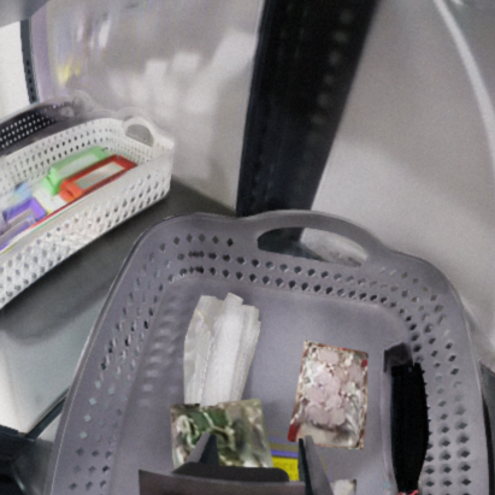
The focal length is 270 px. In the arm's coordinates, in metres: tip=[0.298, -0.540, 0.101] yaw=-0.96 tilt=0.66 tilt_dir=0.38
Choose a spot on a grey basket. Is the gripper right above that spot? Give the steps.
Grey basket: pixel (145, 438)
Where the gripper would land: (250, 453)
Error right in the image ~ -0.073 m
Error up in the image ~ 0.001 m
Image right, in the arm's axes = (cos(yaw), sin(yaw)) = (cos(-0.96), sin(-0.96)) = (0.574, -0.819)
Image up, in the arm's axes = (-sin(yaw), cos(yaw)) = (0.819, 0.574)
Move = error right * image right + error up * image up = -0.073 * (0.574, -0.819) + 0.001 * (0.819, 0.574) = (-0.041, 0.060) m
Target = tip + move = (0.298, -0.540) + (-0.041, 0.060) = (0.257, -0.480) m
Length of the move = sqrt((-0.041)**2 + 0.060**2) = 0.073 m
Lined up (within 0.02 m)? 0.073 >= 0.02, so no
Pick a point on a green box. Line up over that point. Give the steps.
Green box: pixel (84, 163)
Where the gripper would land: (250, 453)
Error right in the image ~ -0.280 m
Error up in the image ~ 0.332 m
Image right, in the arm's axes = (cos(yaw), sin(yaw)) = (cos(-0.96), sin(-0.96)) = (0.574, -0.819)
Image up, in the arm's axes = (-sin(yaw), cos(yaw)) = (0.819, 0.574)
Move = error right * image right + error up * image up = -0.280 * (0.574, -0.819) + 0.332 * (0.819, 0.574) = (0.111, 0.420) m
Target = tip + move = (0.298, -0.540) + (0.111, 0.420) = (0.409, -0.120) m
Length of the move = sqrt(0.111**2 + 0.420**2) = 0.434 m
Lined up to begin with (within 0.02 m)? 0.434 >= 0.02, so no
